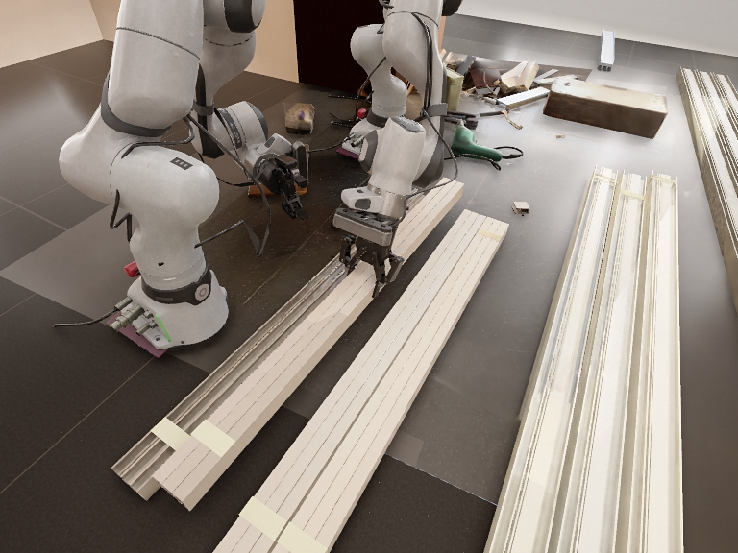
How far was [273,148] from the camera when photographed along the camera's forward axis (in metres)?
1.022

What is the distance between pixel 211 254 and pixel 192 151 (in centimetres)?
58.0

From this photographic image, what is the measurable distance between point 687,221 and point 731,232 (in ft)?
0.381

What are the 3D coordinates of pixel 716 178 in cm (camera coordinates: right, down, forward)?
(119.1, -33.8, 141.2)

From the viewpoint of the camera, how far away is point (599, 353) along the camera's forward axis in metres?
0.839

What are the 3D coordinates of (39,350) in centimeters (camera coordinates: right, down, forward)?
(-66.0, 14.9, 82.5)

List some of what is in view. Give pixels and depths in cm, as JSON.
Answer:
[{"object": "white square tube", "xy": [523, 98], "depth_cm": 185.2}, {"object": "rectangular block", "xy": [629, 112], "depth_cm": 167.9}]

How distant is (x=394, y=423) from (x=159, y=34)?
68.3 cm

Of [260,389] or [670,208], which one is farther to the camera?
[670,208]

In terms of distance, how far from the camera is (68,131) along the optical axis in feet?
4.915

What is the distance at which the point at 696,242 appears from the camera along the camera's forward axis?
1201 millimetres

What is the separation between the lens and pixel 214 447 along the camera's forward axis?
614 mm

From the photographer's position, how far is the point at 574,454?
2.206ft

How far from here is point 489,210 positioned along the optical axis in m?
1.265

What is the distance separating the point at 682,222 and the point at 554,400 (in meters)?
0.910

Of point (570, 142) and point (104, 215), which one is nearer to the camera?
point (104, 215)

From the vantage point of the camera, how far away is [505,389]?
81.5 centimetres

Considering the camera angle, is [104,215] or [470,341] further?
[104,215]
